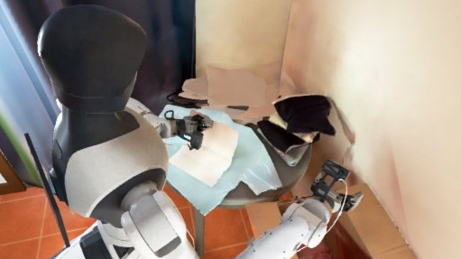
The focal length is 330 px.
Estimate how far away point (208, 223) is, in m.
1.944
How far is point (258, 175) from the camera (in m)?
1.314
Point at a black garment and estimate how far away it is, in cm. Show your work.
Location: (293, 109)
Endpoints: (278, 115), (329, 115)
Size in pixels = 329 - 278 = 51 px
Real size ≈ 19.7 cm
Depth = focal length · real size / size in pixels = 330 · 19.7 / 51 = 127.5 cm
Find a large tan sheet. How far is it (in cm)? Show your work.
Location: (225, 81)
Endpoints: (208, 84), (266, 86)
Size in pixels = √((266 - 208)² + (86 - 84)²) = 58 px
Real size ≈ 29.0 cm
Depth = focal length · real size / size in pixels = 330 · 29.0 / 58 = 165.0 cm
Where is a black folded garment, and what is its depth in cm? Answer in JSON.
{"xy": [280, 137], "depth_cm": 135.6}
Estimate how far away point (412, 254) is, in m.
1.041
